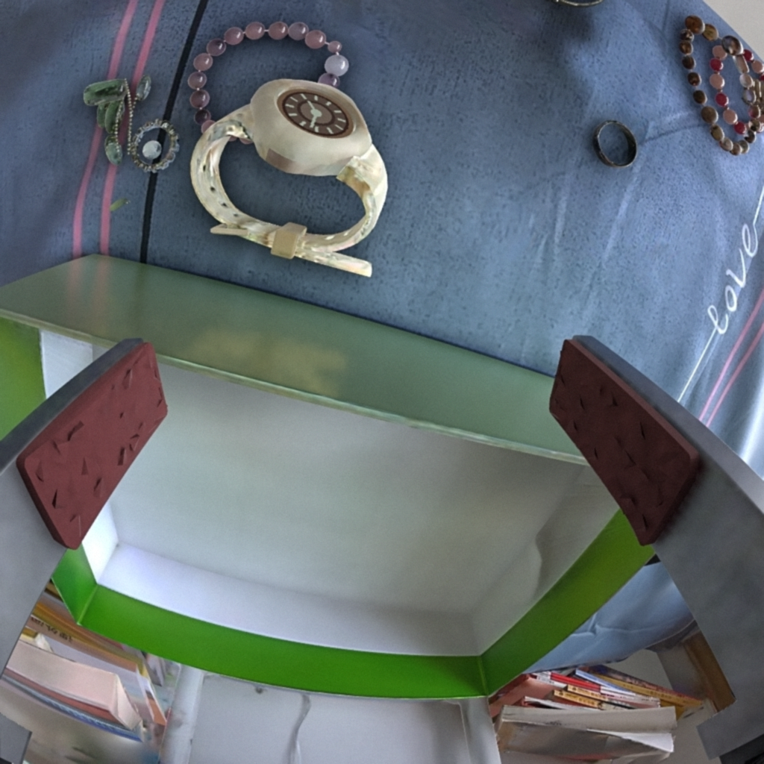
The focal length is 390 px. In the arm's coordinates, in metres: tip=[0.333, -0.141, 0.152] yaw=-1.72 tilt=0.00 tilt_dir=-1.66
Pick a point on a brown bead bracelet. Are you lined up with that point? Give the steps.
Brown bead bracelet: at (738, 147)
Spot straight below the gripper: (359, 278)
Gap right in the image ≈ 0.187 m
Gap up in the image ≈ 0.090 m
Image right, in the arm's axes = (cos(yaw), sin(yaw)) = (cos(-1.72), sin(-1.72)) = (-0.149, -0.989)
Image up, in the arm's axes = (-sin(yaw), cos(yaw)) = (0.989, -0.149)
Move = gap right × image right + gap up × image up = 0.187 × (-0.149, -0.989) + 0.090 × (0.989, -0.149) = (0.061, -0.198) m
Goal = tip + move = (0.333, -0.141) + (0.061, -0.198) = (0.394, -0.339) m
Length of the move = √(0.061² + (-0.198)²) = 0.207 m
Lined up (within 0.02 m)? 0.207 ≥ 0.02, so no
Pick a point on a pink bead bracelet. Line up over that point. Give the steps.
Pink bead bracelet: at (201, 99)
Spot straight below the gripper: (359, 278)
Gap right in the image ≈ -0.060 m
Gap up in the image ≈ 0.076 m
Image right, in the arm's axes = (cos(yaw), sin(yaw)) = (cos(-1.72), sin(-1.72)) = (-0.149, -0.989)
Image up, in the arm's axes = (-sin(yaw), cos(yaw)) = (0.989, -0.149)
Move = gap right × image right + gap up × image up = -0.060 × (-0.149, -0.989) + 0.076 × (0.989, -0.149) = (0.084, 0.048) m
Goal = tip + move = (0.333, -0.141) + (0.084, 0.048) = (0.417, -0.093) m
Length of the move = √(0.084² + 0.048²) = 0.097 m
Already lined up (within 0.02 m)? 0.097 ≥ 0.02, so no
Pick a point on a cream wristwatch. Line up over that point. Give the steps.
Cream wristwatch: at (339, 141)
Spot straight below the gripper: (359, 278)
Gap right in the image ≈ -0.006 m
Gap up in the image ≈ 0.050 m
Image right, in the arm's axes = (cos(yaw), sin(yaw)) = (cos(-1.72), sin(-1.72)) = (-0.149, -0.989)
Image up, in the arm's axes = (-sin(yaw), cos(yaw)) = (0.989, -0.149)
Move = gap right × image right + gap up × image up = -0.006 × (-0.149, -0.989) + 0.050 × (0.989, -0.149) = (0.050, -0.002) m
Goal = tip + move = (0.333, -0.141) + (0.050, -0.002) = (0.383, -0.143) m
Length of the move = √(0.050² + (-0.002)²) = 0.050 m
Already lined up (within 0.02 m)? 0.050 ≥ 0.02, so no
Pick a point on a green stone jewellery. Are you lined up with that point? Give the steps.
Green stone jewellery: at (92, 92)
Spot straight below the gripper: (359, 278)
Gap right in the image ≈ -0.106 m
Gap up in the image ≈ 0.089 m
Image right, in the arm's axes = (cos(yaw), sin(yaw)) = (cos(-1.72), sin(-1.72)) = (-0.149, -0.989)
Image up, in the arm's axes = (-sin(yaw), cos(yaw)) = (0.989, -0.149)
Move = gap right × image right + gap up × image up = -0.106 × (-0.149, -0.989) + 0.089 × (0.989, -0.149) = (0.104, 0.092) m
Goal = tip + move = (0.333, -0.141) + (0.104, 0.092) = (0.437, -0.049) m
Length of the move = √(0.104² + 0.092²) = 0.139 m
Lined up (within 0.02 m)? 0.139 ≥ 0.02, so no
